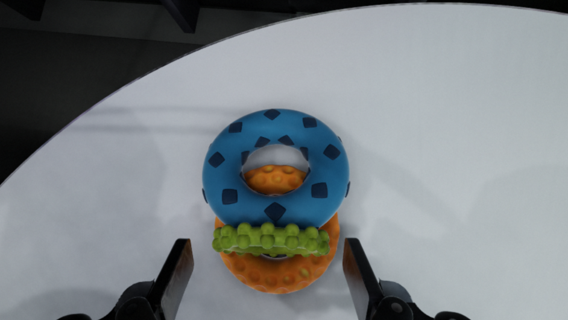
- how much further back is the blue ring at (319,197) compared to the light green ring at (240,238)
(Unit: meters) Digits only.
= 0.021
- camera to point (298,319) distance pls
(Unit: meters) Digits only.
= 0.185
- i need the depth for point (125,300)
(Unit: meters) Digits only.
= 0.104
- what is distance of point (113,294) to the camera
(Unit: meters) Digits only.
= 0.196
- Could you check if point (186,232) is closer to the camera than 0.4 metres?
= yes
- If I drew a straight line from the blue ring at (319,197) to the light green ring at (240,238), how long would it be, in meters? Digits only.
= 0.048
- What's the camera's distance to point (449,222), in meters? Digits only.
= 0.186
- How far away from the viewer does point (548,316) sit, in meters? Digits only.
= 0.174
